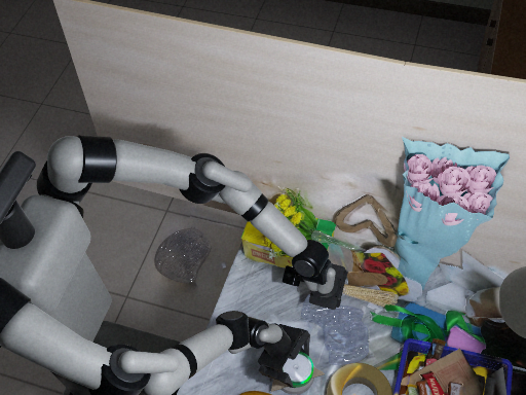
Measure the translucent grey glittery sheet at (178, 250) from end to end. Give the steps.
Actual span: about 18.8 cm
Opposite edges: (161, 242), (202, 263)
Span in the image = sqrt((202 - 161)^2 + (263 - 242)^2) = 46 px
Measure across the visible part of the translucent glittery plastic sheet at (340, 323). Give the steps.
Actual span: about 11.0 cm
Opposite edges: (324, 333), (362, 311)
Span in the image = sqrt((362 - 324)^2 + (333 - 311)^2) = 44 px
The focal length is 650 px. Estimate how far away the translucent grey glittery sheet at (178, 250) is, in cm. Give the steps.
Distance = focal length * actual span / span in the image = 650 * 18.8 / 46 = 265.7 cm
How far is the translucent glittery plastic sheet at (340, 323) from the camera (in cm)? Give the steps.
Distance = focal length * actual span / span in the image = 650 * 11.0 / 44 = 162.5 cm
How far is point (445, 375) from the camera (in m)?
1.422
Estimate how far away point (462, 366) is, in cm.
142.1
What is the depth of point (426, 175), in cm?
132.3
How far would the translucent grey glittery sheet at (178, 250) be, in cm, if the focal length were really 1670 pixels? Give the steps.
Distance = focal length * actual span / span in the image = 1670 * 18.8 / 46 = 682.5 cm
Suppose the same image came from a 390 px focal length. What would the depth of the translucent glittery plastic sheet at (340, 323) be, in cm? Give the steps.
Distance = focal length * actual span / span in the image = 390 * 11.0 / 44 = 97.5 cm
